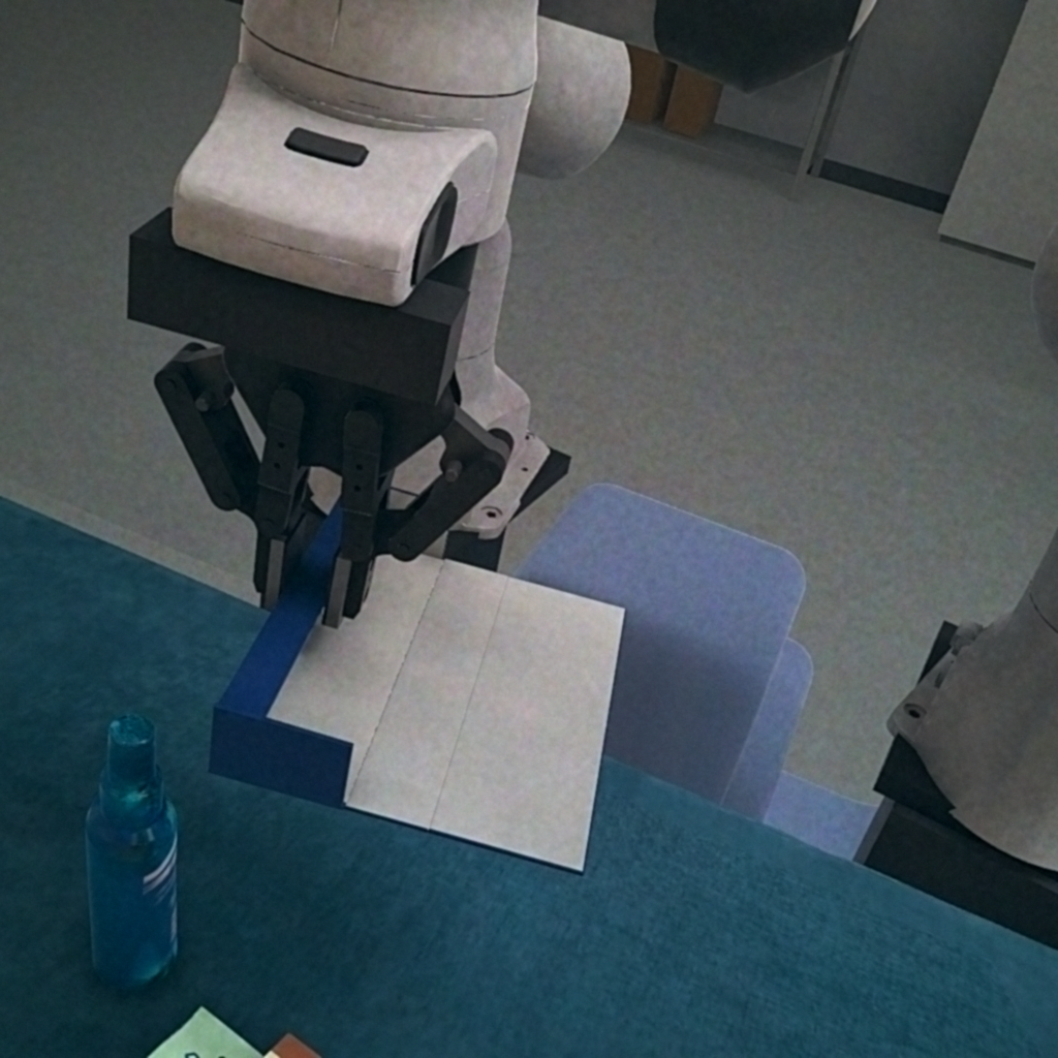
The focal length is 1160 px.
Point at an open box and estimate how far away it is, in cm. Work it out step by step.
Position in the image: (463, 738)
Edges: (260, 630), (607, 728)
Span in the image = √((607 − 260)² + (728 − 630)²) = 361 px
Actual span ≈ 14.5 cm
Distance = focal length × actual span ÷ span in the image = 1160 × 14.5 ÷ 361 = 46.6 cm
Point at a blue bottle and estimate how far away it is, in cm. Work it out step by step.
Position in the image: (142, 864)
Edges: (86, 851), (175, 851)
Span in the image = 175 − 86 = 89 px
Actual span ≈ 3.6 cm
Distance = focal length × actual span ÷ span in the image = 1160 × 3.6 ÷ 89 = 46.9 cm
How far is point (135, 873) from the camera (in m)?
0.49
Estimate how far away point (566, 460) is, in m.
0.99
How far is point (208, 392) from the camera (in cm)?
42.0
